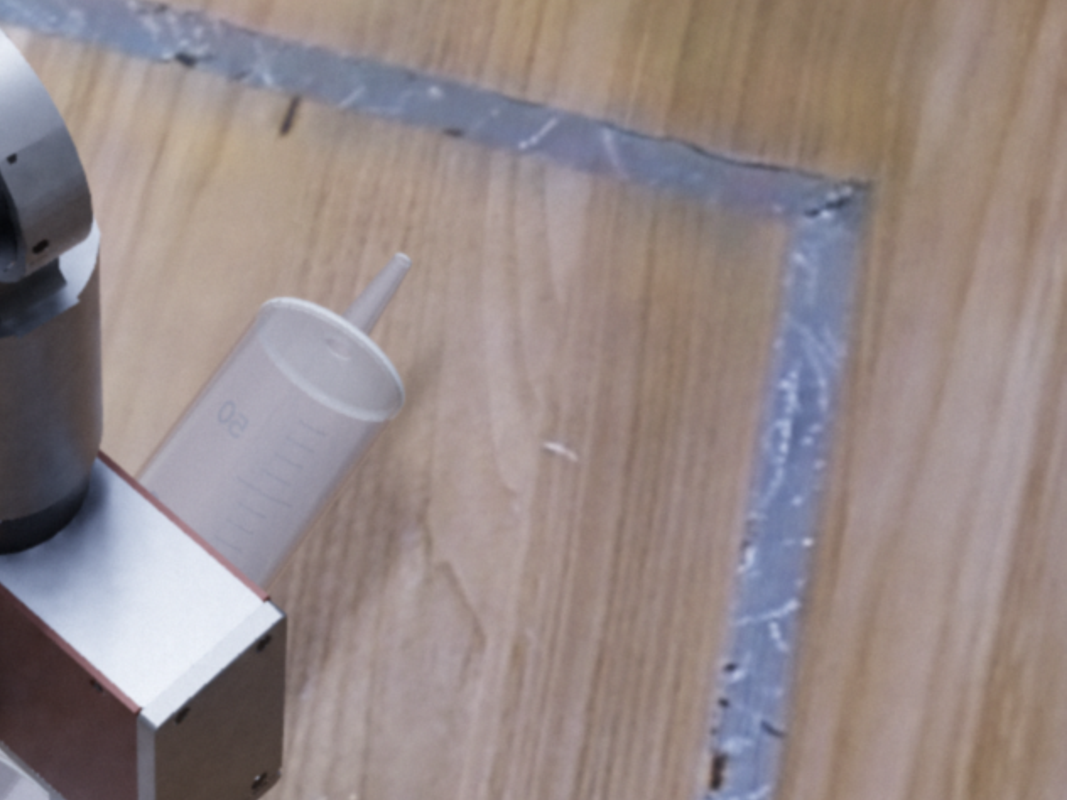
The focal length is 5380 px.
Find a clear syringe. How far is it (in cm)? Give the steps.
Position in the image: (274, 387)
Edges: (231, 345), (371, 450)
Span in pixels = √((371 - 231)² + (450 - 345)²) = 175 px
True span ≈ 4.7 cm
Depth = focal length × true span / span in pixels = 5380 × 4.7 / 175 = 144.5 cm
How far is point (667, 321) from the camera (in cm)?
155.3
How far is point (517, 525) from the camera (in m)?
1.520
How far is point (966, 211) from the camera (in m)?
1.580
